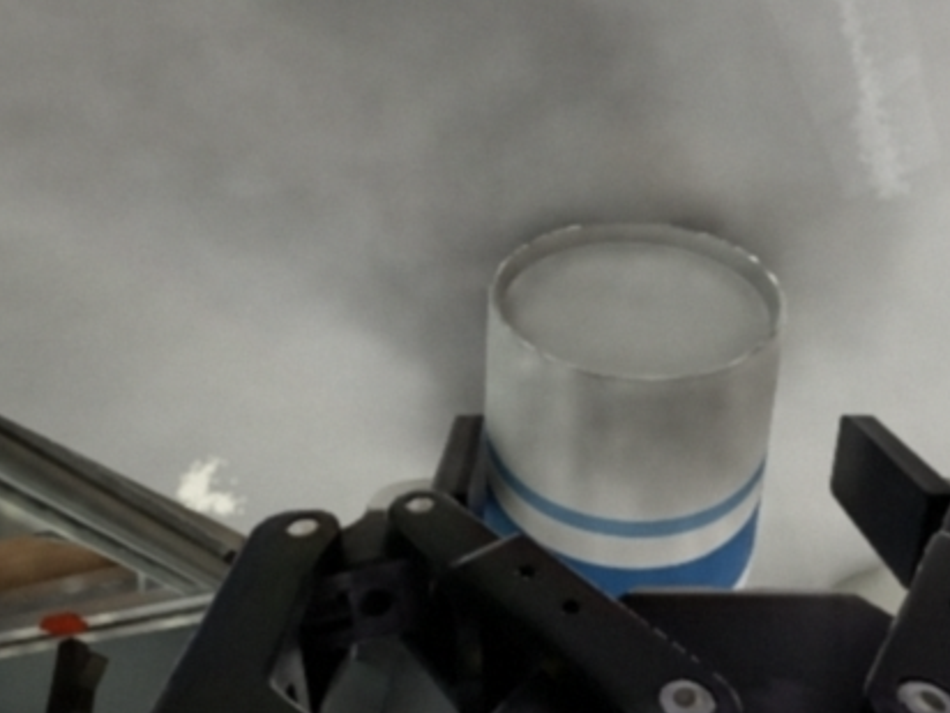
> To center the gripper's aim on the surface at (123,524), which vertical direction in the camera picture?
down
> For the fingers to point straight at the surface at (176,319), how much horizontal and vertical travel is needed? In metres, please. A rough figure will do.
0.13 m to the left, then 0.02 m up
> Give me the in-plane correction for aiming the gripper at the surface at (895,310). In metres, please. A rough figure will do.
0.07 m to the right, then 0.03 m up
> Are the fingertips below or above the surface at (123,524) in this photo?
above
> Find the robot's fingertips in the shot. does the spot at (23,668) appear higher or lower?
lower
